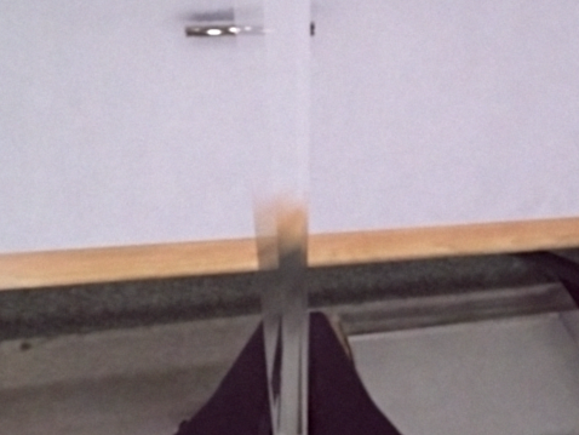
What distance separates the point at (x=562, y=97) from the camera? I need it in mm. 369
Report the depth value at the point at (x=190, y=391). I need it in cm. 176.0
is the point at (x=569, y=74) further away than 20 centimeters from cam yes
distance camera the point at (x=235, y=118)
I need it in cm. 33.9
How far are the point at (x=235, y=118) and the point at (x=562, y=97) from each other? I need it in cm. 23.9
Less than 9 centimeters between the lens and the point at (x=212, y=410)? yes
